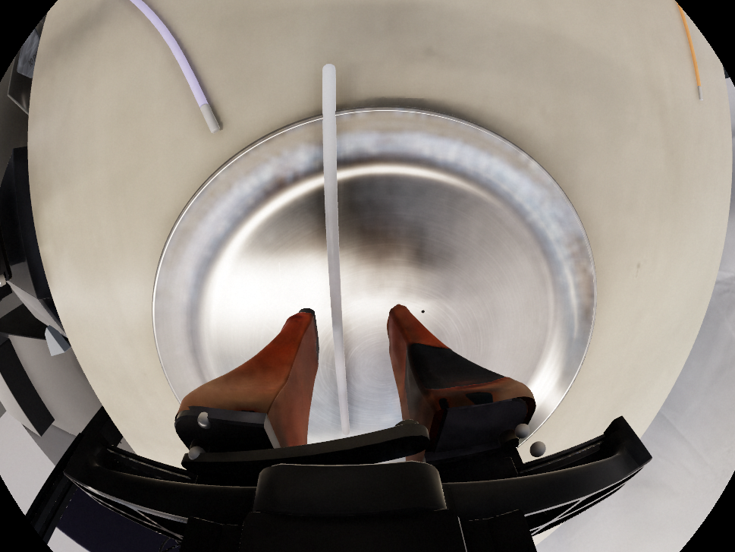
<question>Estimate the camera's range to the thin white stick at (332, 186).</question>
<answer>about 10.3 cm</answer>
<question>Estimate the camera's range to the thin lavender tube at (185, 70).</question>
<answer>about 9.3 cm</answer>
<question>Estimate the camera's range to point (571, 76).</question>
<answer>about 10.3 cm</answer>
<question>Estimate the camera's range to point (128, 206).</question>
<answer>about 11.8 cm</answer>
